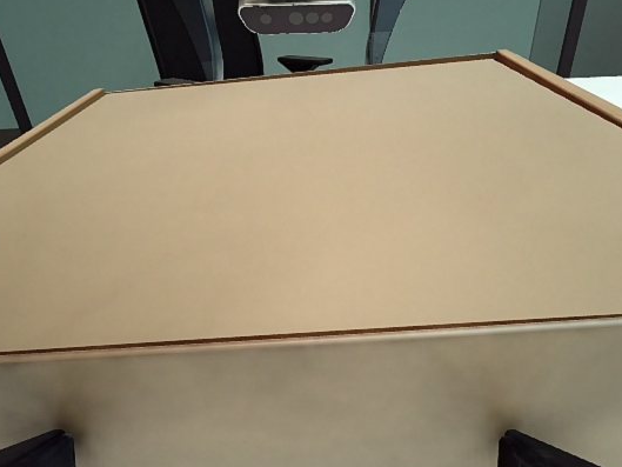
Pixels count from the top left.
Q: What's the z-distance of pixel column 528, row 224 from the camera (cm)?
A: About 8.9 centimetres from the camera.
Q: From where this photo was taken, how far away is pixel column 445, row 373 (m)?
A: Pixel column 445, row 373 sits about 0.069 metres away.
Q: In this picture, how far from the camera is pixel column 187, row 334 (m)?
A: Close to 0.070 metres.
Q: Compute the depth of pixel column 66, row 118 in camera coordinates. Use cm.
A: 19.5 centimetres, roughly.
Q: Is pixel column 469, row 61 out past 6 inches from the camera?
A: yep
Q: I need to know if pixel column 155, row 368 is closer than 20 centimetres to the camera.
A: yep
